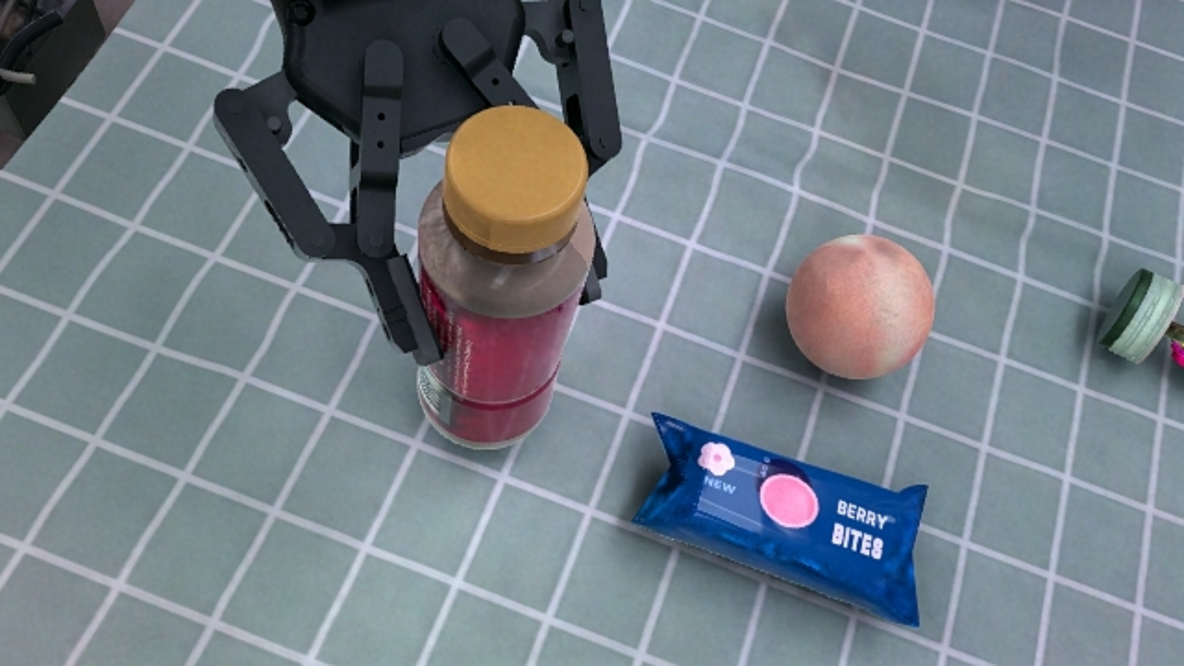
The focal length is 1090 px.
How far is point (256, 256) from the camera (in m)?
0.481
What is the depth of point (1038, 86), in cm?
58.8
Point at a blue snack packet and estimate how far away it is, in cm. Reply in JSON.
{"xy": [831, 531], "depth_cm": 42.1}
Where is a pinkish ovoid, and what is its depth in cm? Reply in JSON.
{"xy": [853, 302], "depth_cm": 44.2}
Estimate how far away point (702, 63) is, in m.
0.565
